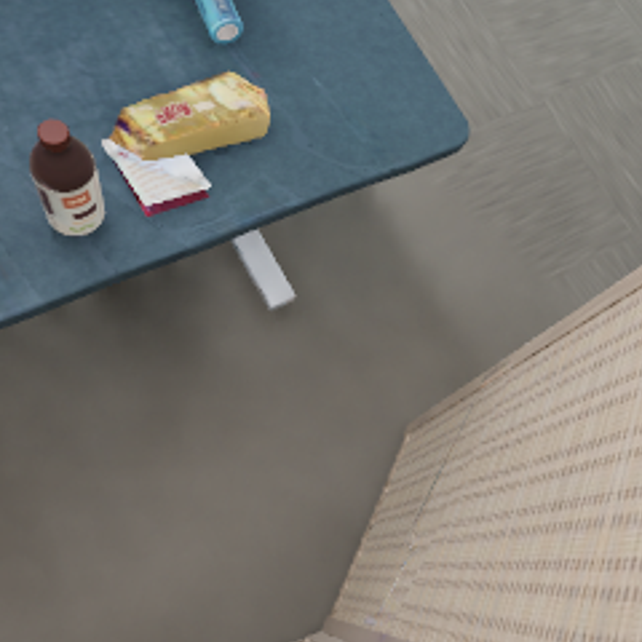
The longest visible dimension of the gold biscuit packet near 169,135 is 22.1 centimeters.
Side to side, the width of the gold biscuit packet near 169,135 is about 8.7 centimeters.
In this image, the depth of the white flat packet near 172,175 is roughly 92.6 centimeters.
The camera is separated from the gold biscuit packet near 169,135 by 90.6 centimeters.
